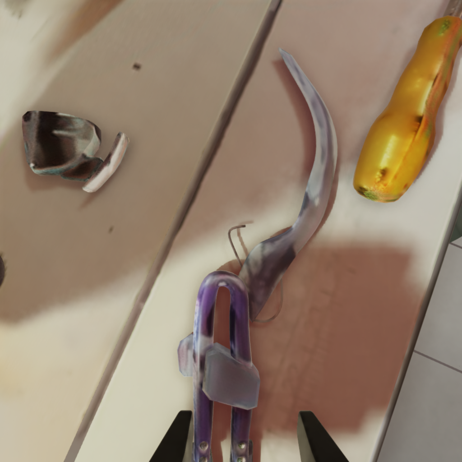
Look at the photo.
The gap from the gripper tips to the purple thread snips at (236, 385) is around 1.5 centimeters.
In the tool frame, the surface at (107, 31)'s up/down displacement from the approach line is 13.6 centimeters up.
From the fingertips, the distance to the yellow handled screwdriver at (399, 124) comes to 12.3 centimeters.
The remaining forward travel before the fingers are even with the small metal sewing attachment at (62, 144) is 6.4 centimeters.
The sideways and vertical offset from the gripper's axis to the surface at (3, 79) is 11.6 centimeters left and 11.3 centimeters up.
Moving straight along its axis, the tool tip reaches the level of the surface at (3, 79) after 8.8 centimeters.
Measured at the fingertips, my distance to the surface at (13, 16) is 21.1 centimeters.
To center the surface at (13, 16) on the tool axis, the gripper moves 11.4 centimeters left and 14.4 centimeters up.
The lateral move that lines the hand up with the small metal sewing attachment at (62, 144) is 7.9 centimeters left.
